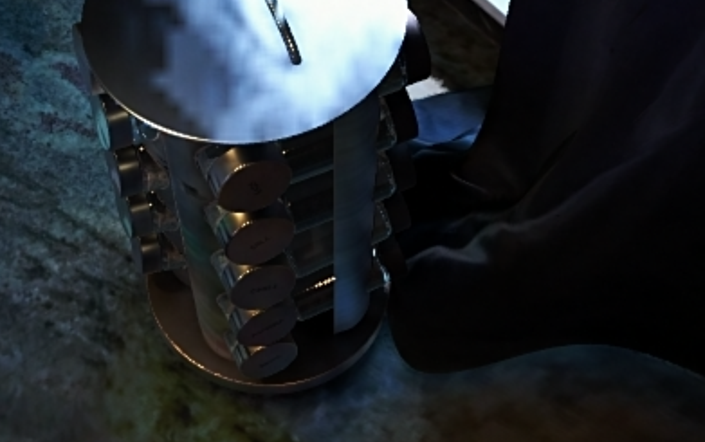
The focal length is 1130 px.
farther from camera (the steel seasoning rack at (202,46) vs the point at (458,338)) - The point at (458,338)
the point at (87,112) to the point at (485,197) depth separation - 0.152m
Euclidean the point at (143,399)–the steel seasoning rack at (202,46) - 0.353m
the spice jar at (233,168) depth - 0.606m
